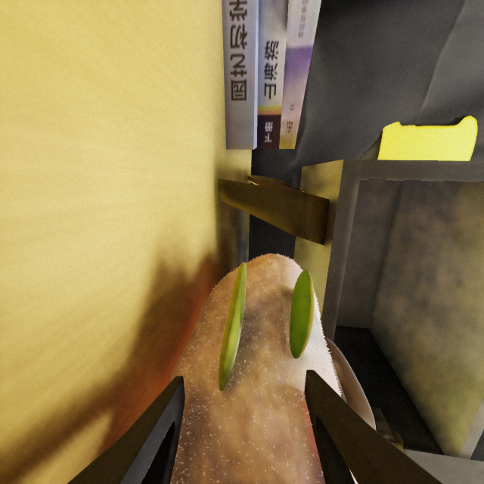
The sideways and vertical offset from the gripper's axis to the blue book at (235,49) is 0.3 in to the left and 8.1 in up.
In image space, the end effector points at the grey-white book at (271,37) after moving up.
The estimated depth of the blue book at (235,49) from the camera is 9.0 in.
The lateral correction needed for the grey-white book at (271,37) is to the right.
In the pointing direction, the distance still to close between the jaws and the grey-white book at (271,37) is 8.7 in.
